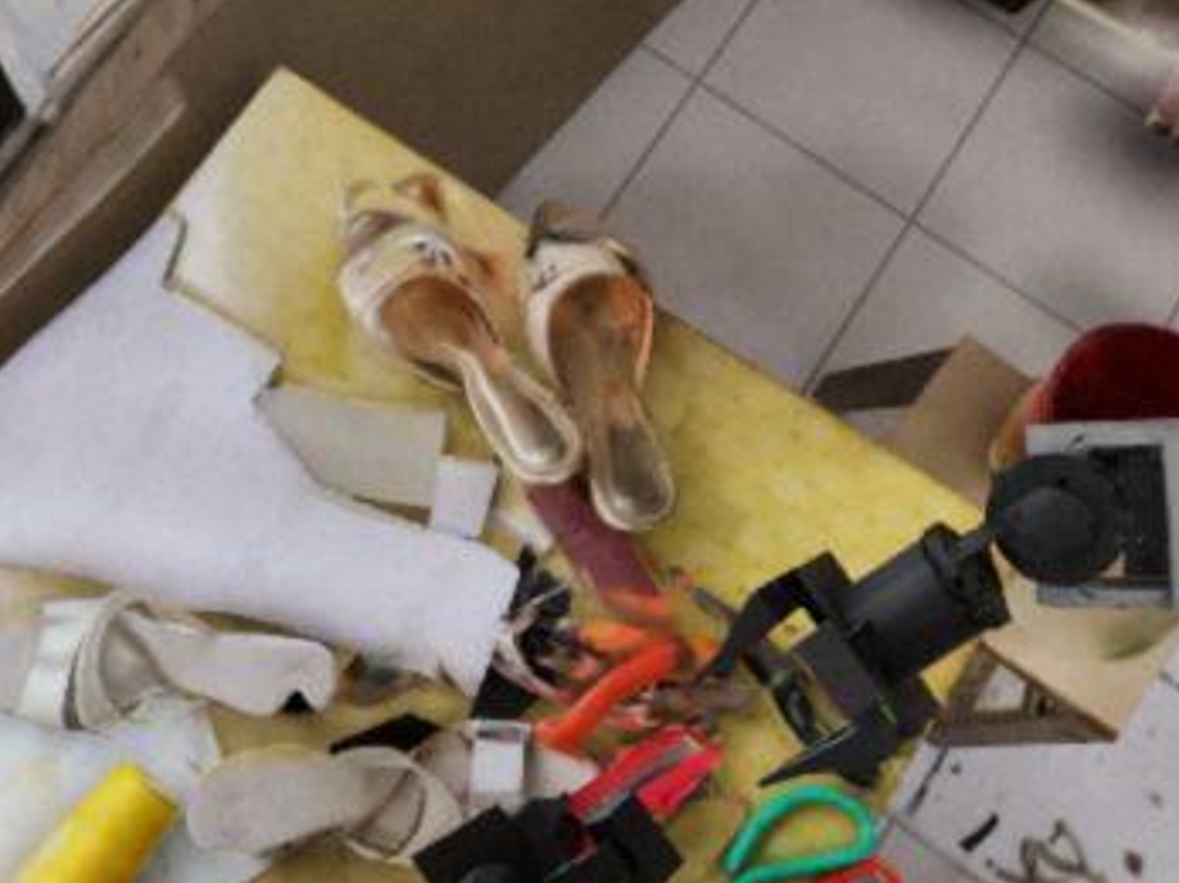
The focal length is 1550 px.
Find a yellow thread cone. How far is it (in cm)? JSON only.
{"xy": [107, 840], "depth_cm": 101.8}
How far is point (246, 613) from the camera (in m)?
1.108
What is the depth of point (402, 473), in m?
1.147
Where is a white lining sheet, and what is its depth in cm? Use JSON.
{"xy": [62, 443], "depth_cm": 115.2}
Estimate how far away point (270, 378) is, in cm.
117.9
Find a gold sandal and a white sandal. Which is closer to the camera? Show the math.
Gold sandal: at (562, 253), depth ≈ 116.8 cm
White sandal: at (83, 684), depth ≈ 103.8 cm
Comparison: 103.8 < 116.8
Closer to the camera: white sandal
